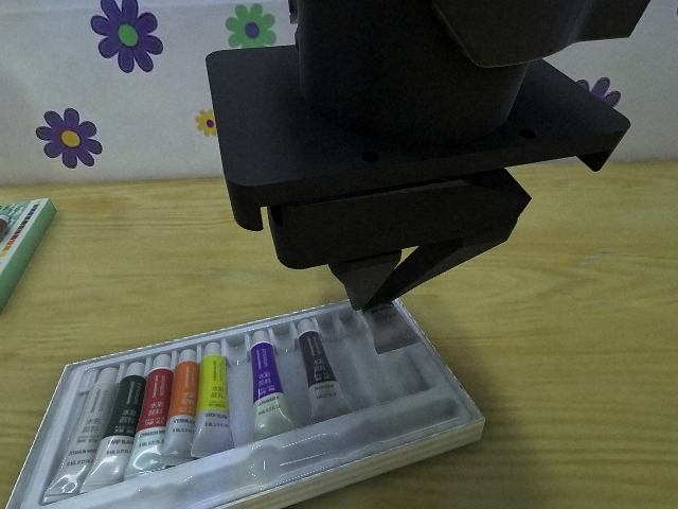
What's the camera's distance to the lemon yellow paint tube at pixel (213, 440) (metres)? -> ~0.161 m
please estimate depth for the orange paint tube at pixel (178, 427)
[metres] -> ~0.163 m
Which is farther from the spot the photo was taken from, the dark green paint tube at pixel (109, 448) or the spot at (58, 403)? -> the spot at (58, 403)
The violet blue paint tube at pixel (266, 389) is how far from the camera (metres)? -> ~0.178 m
